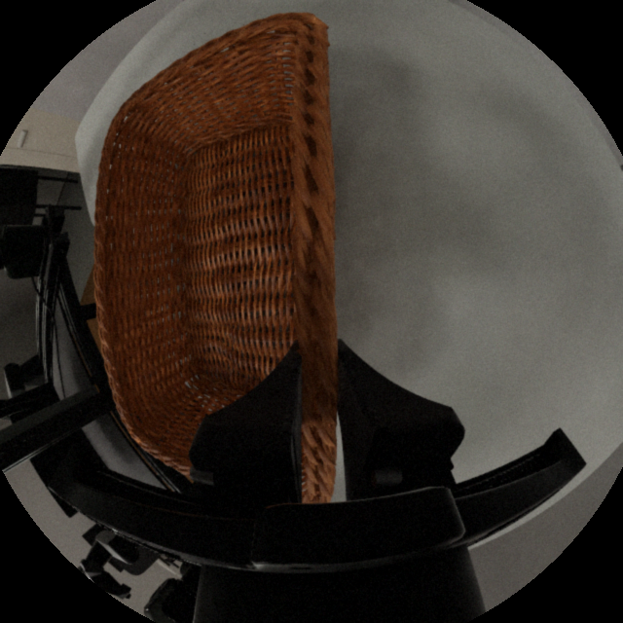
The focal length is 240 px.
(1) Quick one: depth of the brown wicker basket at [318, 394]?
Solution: 8.9 cm
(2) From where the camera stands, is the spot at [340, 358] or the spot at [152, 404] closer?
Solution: the spot at [340, 358]
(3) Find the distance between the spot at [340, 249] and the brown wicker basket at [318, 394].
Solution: 11.3 cm
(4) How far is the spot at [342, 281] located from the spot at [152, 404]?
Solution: 19.7 cm
